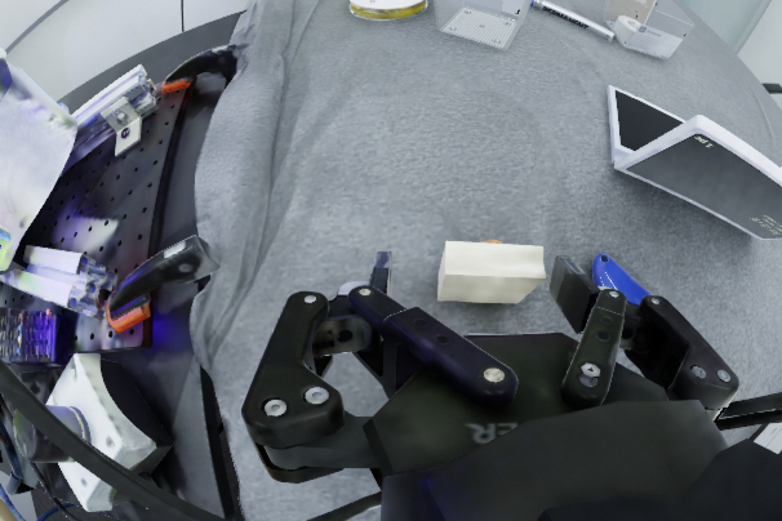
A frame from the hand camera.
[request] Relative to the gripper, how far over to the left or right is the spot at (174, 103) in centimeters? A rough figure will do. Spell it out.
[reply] Twenty-eight centimetres to the left
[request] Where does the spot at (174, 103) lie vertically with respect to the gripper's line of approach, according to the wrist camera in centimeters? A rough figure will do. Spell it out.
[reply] Eleven centimetres up
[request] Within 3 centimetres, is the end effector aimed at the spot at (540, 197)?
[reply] No
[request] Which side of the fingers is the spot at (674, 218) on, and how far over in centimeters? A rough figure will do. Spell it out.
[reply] Twenty centimetres to the right
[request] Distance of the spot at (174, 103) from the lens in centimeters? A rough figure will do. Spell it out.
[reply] Twenty-seven centimetres
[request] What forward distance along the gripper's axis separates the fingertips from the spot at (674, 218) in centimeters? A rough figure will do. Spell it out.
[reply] Seven centimetres
